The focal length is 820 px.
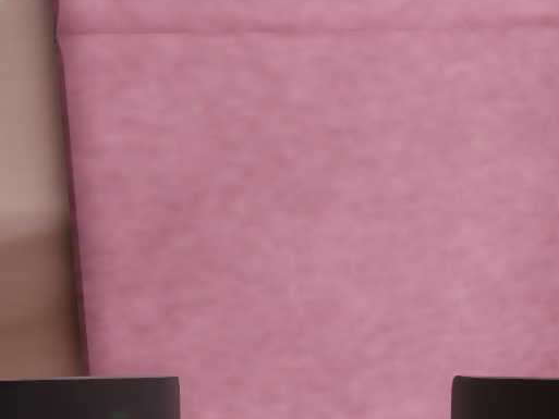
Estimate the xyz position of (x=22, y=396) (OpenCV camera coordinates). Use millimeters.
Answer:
(-17, 13, 56)

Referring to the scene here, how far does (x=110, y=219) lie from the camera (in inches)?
5.63

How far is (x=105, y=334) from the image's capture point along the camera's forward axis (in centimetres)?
14.6

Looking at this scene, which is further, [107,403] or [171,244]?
[171,244]

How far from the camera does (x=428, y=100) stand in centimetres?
15.2

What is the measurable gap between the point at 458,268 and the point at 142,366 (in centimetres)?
6.2

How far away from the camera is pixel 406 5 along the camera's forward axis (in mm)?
148

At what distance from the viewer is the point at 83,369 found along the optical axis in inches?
5.83

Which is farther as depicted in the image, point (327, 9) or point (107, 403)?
point (327, 9)

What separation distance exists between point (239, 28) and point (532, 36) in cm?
5.6

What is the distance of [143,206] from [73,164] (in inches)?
0.54

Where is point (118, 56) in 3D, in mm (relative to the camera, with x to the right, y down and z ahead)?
(-27, -26, 139)

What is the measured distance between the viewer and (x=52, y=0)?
0.450 feet

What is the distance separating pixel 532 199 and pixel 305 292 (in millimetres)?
48

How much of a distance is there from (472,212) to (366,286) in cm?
2.5

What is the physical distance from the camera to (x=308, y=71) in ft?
0.48

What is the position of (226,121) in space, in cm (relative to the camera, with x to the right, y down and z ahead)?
(-0.9, -1.5, 14.5)

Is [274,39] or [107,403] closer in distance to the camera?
[107,403]

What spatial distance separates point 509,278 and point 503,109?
0.03m

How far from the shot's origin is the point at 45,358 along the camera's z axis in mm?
150

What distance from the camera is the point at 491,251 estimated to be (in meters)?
0.16
